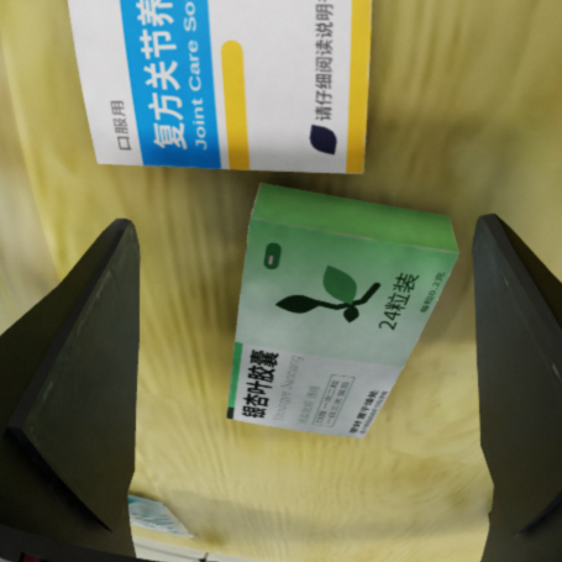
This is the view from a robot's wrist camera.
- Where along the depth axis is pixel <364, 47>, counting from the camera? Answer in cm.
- Depth: 10.6 cm.
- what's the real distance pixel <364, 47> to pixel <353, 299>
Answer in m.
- It comes to 0.086 m.
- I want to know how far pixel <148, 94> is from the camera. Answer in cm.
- 12.1 cm from the camera.
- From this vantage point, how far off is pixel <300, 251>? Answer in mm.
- Roughly 152 mm from the viewpoint.
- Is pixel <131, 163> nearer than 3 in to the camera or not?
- No.
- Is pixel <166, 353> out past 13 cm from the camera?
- Yes.
